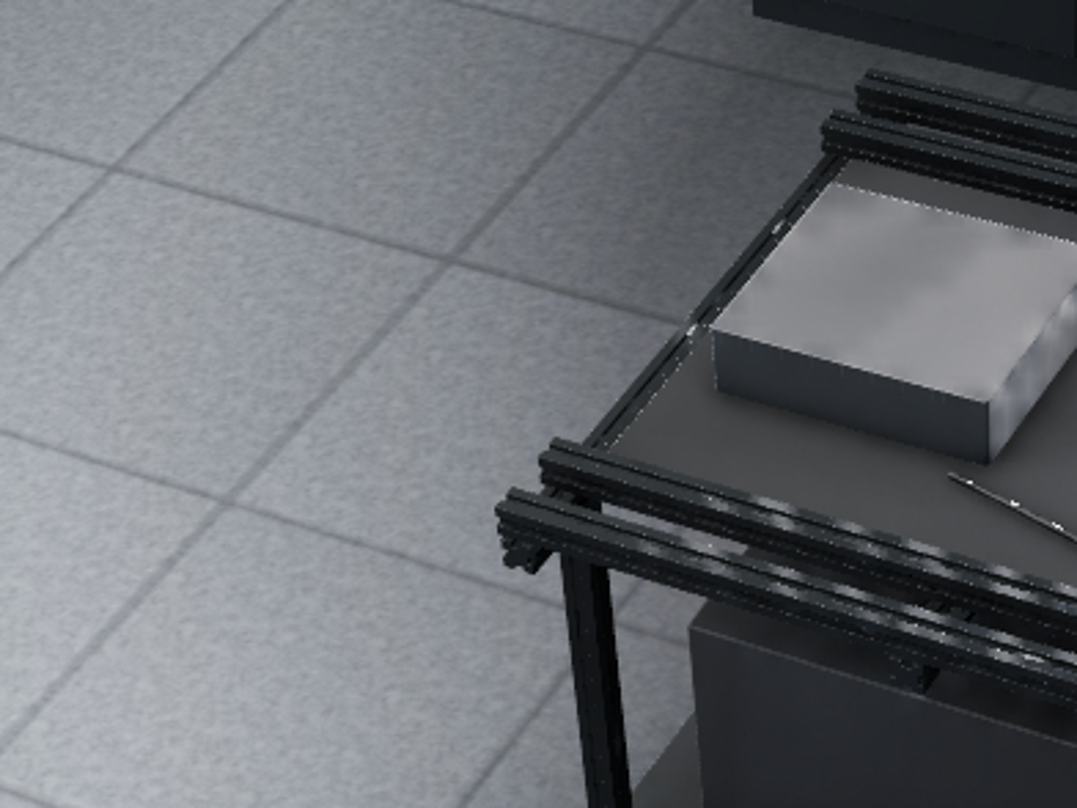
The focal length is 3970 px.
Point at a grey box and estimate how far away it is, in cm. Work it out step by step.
Position in the image: (935, 331)
Endpoints: (752, 277), (1063, 363)
Apparent size = √((1063 - 752)² + (363 - 277)²) = 323 px
Actual size ≈ 27.6 cm
Distance from the camera = focal length · actual size / apparent size = 3970 · 27.6 / 323 = 339.2 cm
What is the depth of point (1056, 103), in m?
4.969
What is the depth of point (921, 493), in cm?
329.5
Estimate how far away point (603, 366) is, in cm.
465.8
